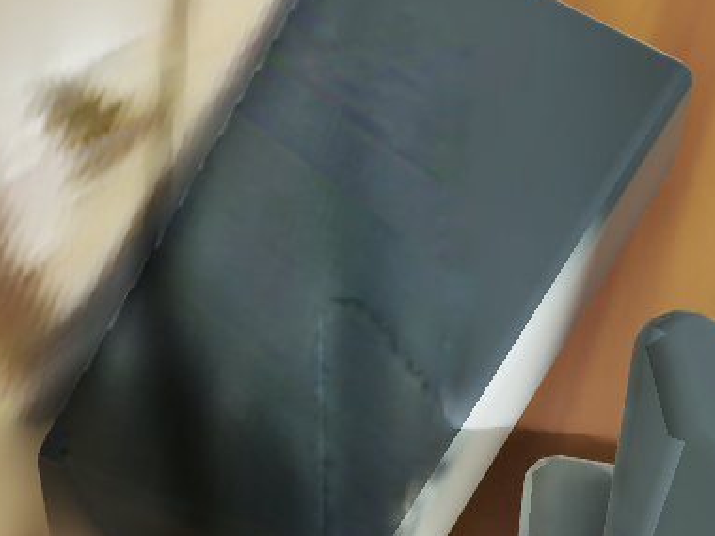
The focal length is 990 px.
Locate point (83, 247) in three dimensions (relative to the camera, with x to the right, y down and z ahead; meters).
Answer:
(-0.031, -0.002, 0.109)

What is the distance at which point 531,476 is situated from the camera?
0.297 feet

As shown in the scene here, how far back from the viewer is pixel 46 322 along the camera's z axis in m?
0.11

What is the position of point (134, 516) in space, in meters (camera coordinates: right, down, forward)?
(-0.025, 0.028, 0.110)

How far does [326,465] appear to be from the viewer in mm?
108

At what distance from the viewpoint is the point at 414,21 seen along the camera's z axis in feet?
0.47

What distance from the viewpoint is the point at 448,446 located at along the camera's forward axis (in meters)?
0.11

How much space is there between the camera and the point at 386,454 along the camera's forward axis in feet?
0.36

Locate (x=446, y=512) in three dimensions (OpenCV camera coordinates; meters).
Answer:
(0.009, 0.027, 0.117)

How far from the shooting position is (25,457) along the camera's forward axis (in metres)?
0.11

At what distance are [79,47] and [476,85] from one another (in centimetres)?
5.7

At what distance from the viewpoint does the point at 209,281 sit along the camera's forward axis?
0.401 feet

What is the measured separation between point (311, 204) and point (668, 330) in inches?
2.50

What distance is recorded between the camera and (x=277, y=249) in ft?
0.41
